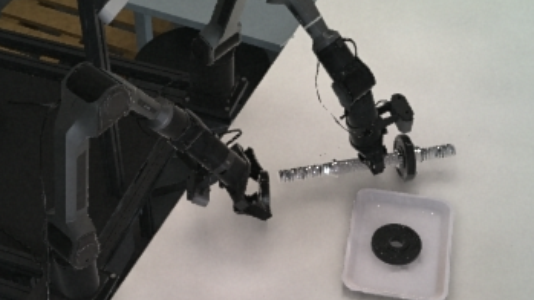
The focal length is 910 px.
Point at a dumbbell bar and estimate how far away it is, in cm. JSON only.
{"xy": [334, 169], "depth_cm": 181.2}
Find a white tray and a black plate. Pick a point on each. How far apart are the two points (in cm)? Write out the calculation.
White tray: at (424, 276), depth: about 170.2 cm
Black plate: at (409, 251), depth: about 172.1 cm
Offset across the image: about 5.2 cm
Depth offset = 172.1 - 170.2 = 1.9 cm
Total distance = sqrt(offset across the image^2 + depth offset^2) = sqrt(5.2^2 + 1.9^2) = 5.5 cm
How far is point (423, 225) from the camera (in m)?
1.78
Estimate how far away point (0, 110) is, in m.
2.07
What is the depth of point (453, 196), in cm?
182.8
